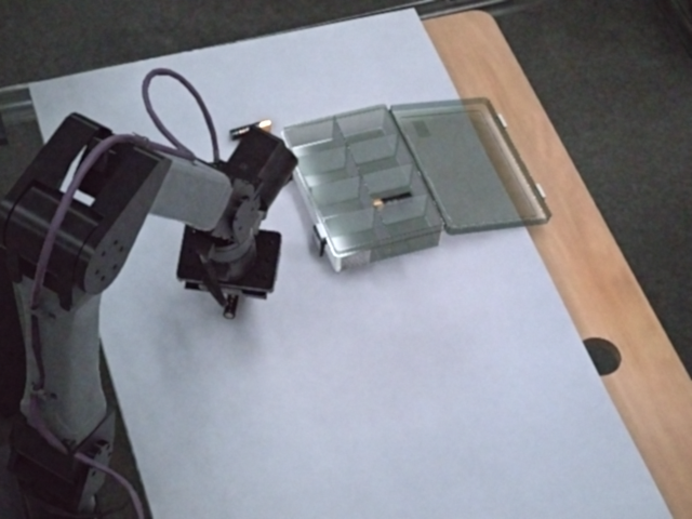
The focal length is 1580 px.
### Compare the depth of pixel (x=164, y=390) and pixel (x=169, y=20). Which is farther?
Pixel (x=169, y=20).

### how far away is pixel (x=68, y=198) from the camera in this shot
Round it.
1.2 m.

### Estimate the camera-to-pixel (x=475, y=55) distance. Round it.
2.0 m.

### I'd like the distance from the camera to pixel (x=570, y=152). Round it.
2.8 m.

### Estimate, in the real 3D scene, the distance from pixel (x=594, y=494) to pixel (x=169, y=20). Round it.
1.6 m.

